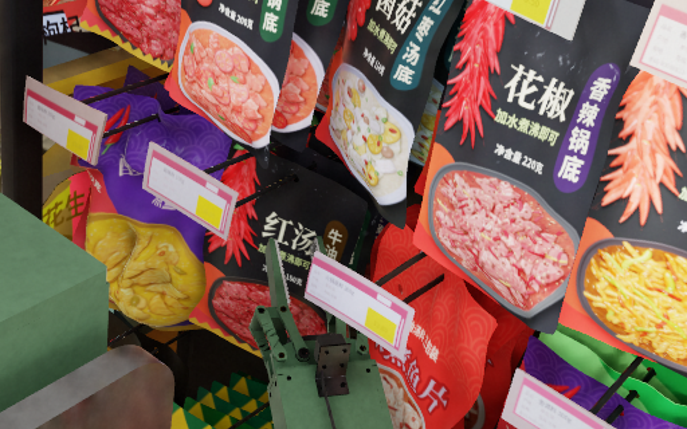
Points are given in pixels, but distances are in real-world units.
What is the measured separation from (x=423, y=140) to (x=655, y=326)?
0.260 m

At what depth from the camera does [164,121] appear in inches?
41.14

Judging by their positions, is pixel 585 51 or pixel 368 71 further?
pixel 368 71

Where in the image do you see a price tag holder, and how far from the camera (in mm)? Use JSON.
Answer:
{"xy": [51, 107], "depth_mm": 953}

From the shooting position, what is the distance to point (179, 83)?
0.947 metres

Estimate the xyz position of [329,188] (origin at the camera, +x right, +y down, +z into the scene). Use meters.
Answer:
(-0.013, -0.025, 0.983)

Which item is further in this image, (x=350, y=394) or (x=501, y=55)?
(x=350, y=394)

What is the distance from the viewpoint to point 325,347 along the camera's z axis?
0.872 metres

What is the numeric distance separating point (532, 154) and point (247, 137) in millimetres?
273

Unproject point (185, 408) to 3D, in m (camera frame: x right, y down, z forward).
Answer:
(-0.178, 0.219, 1.178)

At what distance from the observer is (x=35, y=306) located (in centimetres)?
41.6

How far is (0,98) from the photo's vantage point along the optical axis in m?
1.038

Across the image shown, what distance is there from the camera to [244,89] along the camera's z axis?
872mm

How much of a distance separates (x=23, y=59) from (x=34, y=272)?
62.4 cm

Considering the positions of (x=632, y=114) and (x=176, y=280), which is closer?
(x=632, y=114)

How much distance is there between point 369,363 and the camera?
912 millimetres

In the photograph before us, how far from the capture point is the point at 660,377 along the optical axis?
2.713 feet

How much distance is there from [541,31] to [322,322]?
43.9 centimetres
